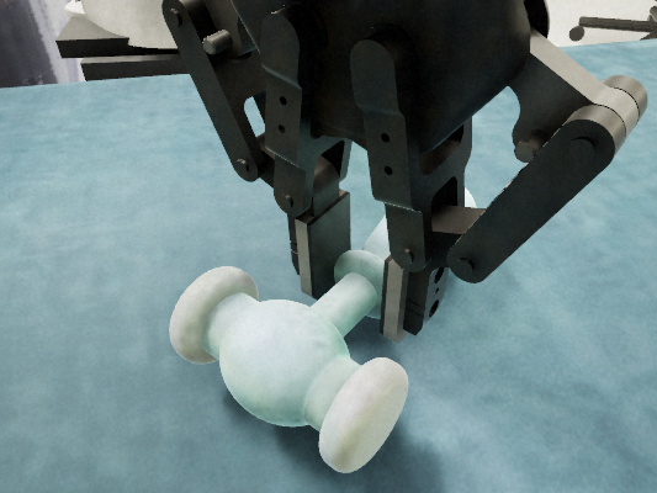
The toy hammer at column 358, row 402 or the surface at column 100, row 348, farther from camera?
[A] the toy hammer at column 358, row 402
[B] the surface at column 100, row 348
B
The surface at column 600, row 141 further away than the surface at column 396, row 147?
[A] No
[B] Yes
A
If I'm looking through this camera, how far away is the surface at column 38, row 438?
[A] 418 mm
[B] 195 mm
B
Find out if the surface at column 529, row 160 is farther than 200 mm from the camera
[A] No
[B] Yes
A
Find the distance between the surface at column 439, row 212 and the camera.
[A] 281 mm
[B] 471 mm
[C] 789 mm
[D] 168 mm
D
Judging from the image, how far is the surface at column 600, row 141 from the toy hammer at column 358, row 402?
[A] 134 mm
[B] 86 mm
B
